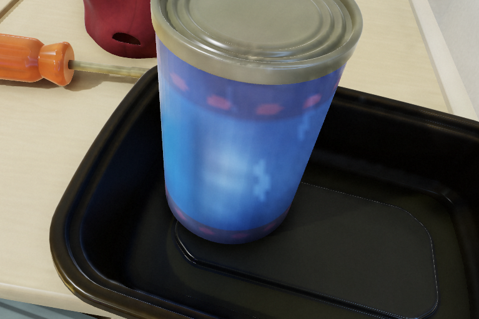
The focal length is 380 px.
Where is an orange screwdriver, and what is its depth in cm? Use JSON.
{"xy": [22, 58], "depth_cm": 24.4}
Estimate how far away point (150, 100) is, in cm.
21.0
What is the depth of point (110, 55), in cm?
29.4
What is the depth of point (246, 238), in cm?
19.3
